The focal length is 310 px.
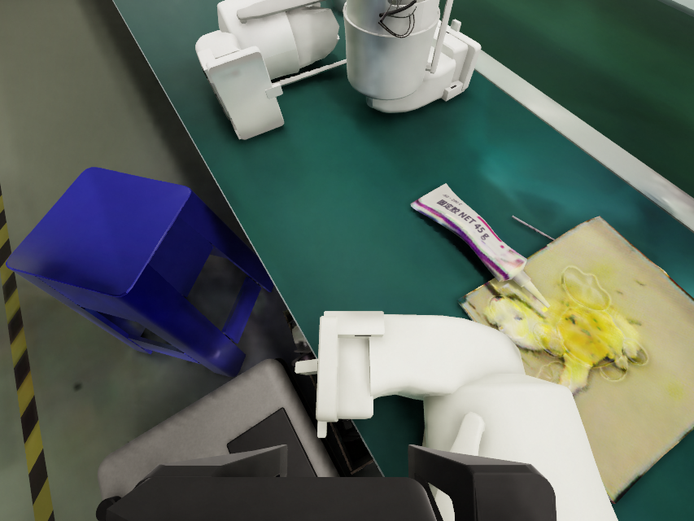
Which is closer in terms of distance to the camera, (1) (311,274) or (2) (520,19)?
(1) (311,274)

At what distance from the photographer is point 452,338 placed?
199 mm

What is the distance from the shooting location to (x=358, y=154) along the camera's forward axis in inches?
15.22

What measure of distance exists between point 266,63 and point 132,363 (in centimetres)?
103.1

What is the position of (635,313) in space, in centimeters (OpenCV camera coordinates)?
(25.9, 4.7, 27.7)

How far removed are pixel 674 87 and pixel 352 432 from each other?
2.919 ft

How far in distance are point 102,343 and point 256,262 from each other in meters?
0.592

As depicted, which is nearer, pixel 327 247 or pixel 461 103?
pixel 327 247

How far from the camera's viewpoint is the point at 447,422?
18.3cm

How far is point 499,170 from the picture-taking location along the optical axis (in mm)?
372

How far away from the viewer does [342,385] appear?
0.183 metres

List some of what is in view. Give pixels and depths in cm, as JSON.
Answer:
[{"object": "blue plastic stool", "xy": [110, 264], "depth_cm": 59.1}]

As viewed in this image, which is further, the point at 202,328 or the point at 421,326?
the point at 202,328

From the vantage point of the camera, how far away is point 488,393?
17.5cm

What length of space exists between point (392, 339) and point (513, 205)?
0.810 feet

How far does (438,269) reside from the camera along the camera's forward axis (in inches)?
12.30

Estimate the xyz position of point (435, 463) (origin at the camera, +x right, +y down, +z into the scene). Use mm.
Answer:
(30, 68, 104)

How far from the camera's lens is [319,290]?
0.996 feet
